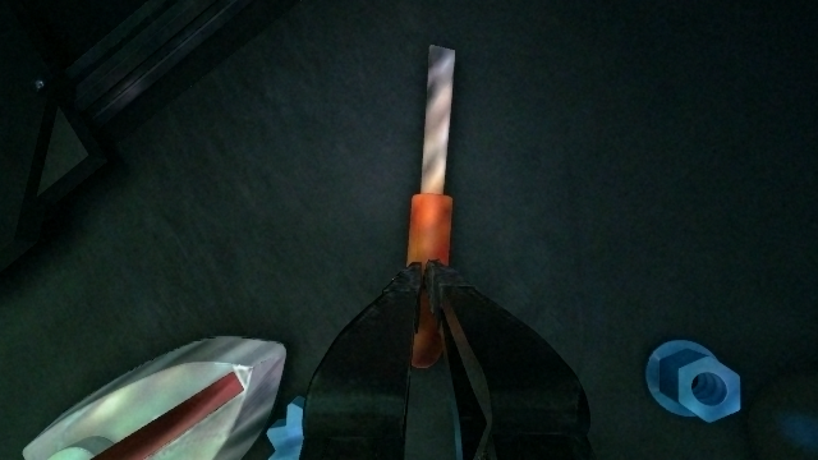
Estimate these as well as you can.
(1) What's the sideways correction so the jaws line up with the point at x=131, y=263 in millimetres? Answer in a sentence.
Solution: In the left-right direction, the point at x=131, y=263 is displaced from the claw by 163 millimeters to the left.
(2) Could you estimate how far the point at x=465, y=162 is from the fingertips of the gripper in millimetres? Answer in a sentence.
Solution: The distance from the fingertips to the point at x=465, y=162 is 62 millimeters.
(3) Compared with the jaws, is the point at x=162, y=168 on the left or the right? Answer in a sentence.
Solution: Relative to the gripper, the point at x=162, y=168 is on the left.
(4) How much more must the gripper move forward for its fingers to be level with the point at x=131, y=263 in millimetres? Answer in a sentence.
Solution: In the pointing direction, the distance still to close between the jaws and the point at x=131, y=263 is 30 millimeters.
